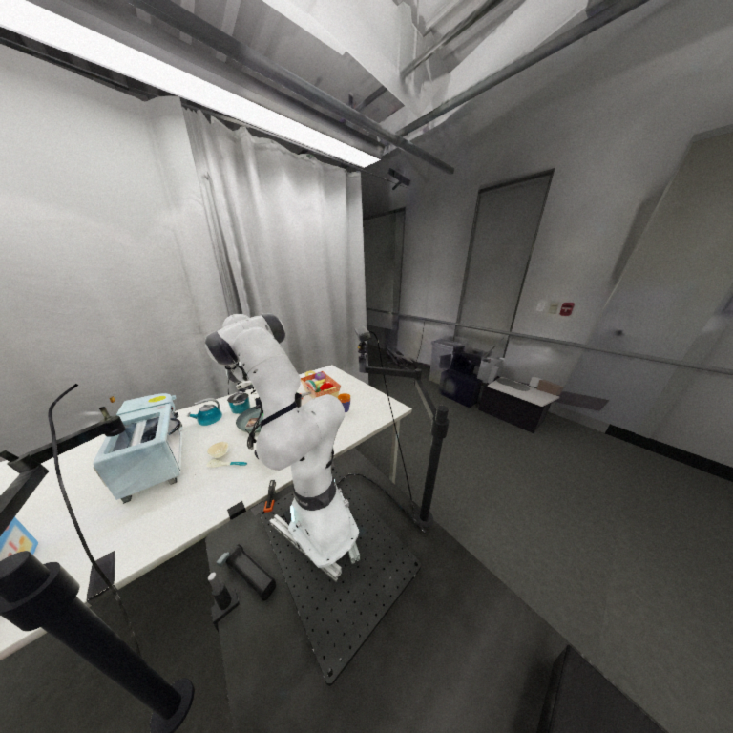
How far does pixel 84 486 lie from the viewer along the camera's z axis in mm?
855

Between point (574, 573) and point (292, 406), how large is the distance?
1873 mm

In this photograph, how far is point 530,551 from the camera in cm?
133.9

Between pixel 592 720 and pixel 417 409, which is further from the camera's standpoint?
pixel 417 409

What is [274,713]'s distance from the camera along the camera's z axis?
16.30 inches

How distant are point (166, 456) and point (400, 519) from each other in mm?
884

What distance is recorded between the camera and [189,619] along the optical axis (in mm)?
1064

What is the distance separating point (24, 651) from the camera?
0.972m

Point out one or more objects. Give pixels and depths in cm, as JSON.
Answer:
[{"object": "black cylinder", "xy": [258, 578], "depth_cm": 57.1}, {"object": "light blue toaster", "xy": [152, 452], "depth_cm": 79.0}]

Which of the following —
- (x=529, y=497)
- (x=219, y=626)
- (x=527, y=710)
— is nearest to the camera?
(x=527, y=710)

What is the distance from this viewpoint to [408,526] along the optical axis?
2.356 feet

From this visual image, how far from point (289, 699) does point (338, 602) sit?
0.154 meters

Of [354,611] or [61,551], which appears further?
[61,551]

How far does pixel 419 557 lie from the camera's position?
2.093 feet

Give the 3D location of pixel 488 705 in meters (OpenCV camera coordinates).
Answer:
(0.232, 0.648, 0.419)

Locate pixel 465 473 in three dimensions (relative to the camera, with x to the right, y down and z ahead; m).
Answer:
(0.833, 0.905, 1.847)

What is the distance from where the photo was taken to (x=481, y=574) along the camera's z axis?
0.602 meters

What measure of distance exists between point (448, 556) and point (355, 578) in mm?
273
